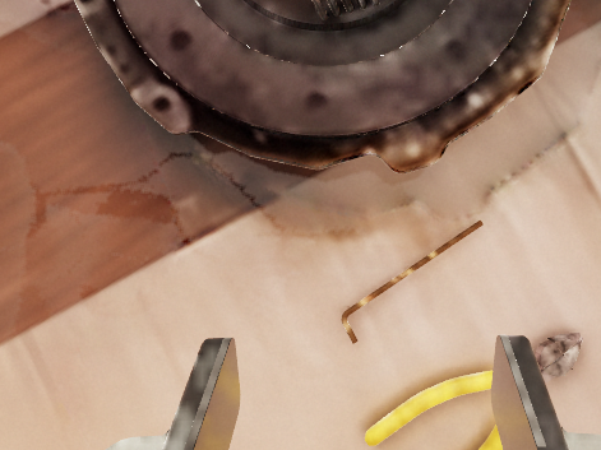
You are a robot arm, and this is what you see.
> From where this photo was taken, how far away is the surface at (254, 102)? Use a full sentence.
The surface at (254, 102) sits 272 mm from the camera.
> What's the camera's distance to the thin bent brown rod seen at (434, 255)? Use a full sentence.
The camera is separated from the thin bent brown rod seen at (434, 255) by 302 mm.
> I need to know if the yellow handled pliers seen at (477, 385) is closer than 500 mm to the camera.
Yes.
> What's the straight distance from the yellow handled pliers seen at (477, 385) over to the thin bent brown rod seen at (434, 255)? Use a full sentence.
The segment joining the yellow handled pliers seen at (477, 385) and the thin bent brown rod seen at (434, 255) has a length of 68 mm.
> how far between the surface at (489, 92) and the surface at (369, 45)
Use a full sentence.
The surface at (489, 92) and the surface at (369, 45) sit about 62 mm from each other.
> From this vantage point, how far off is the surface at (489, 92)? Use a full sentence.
The z-distance from the camera to the surface at (489, 92) is 263 mm.
